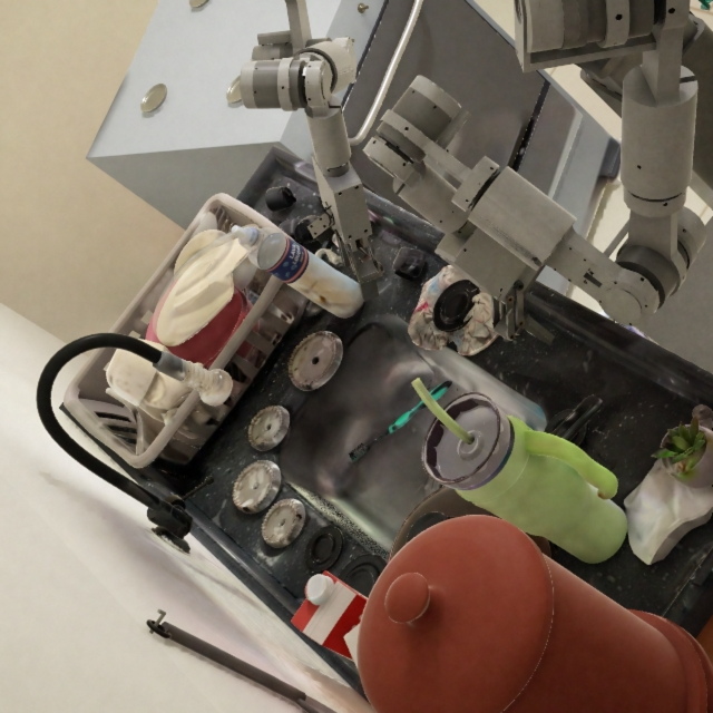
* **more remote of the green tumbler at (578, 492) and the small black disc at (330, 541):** the small black disc
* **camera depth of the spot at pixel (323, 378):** 2.54 meters
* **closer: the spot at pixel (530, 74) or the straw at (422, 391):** the straw at (422, 391)
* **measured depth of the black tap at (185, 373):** 2.15 meters
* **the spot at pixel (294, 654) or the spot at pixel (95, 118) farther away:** the spot at pixel (95, 118)
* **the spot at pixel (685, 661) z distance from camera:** 1.59 meters
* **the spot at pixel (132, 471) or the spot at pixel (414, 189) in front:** the spot at pixel (414, 189)
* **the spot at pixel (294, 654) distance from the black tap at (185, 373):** 0.36 meters
